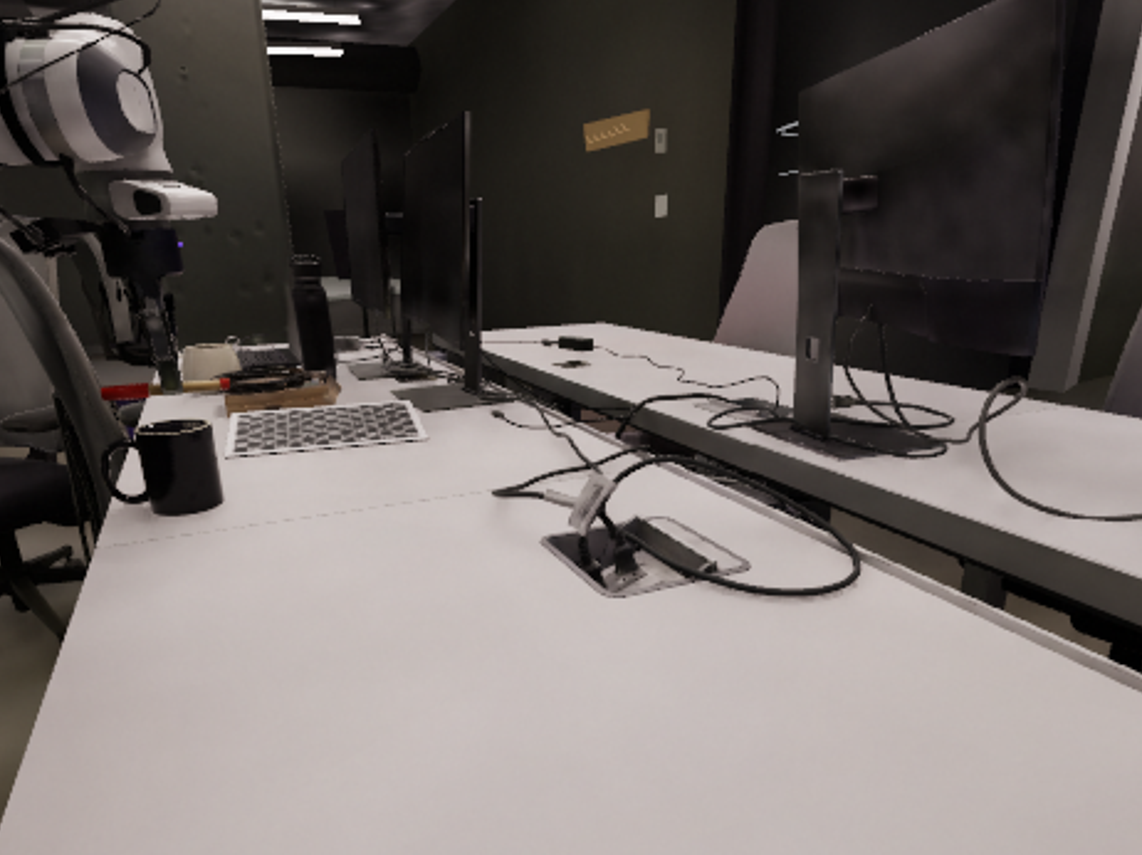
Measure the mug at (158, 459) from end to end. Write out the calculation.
True size ~ 11.2 cm
Opposite edges: (152, 423), (168, 516)
Apparent size = sqrt((168 - 152)**2 + (516 - 423)**2) = 94 px
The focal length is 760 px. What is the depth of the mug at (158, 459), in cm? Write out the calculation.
Depth = focal length * true size / apparent size = 760 * 11.2 / 94 = 90.6 cm
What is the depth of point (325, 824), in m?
0.404
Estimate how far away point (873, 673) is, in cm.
53.1
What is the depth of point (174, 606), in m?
0.654
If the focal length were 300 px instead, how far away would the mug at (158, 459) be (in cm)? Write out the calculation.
Depth = focal length * true size / apparent size = 300 * 11.2 / 94 = 35.7 cm
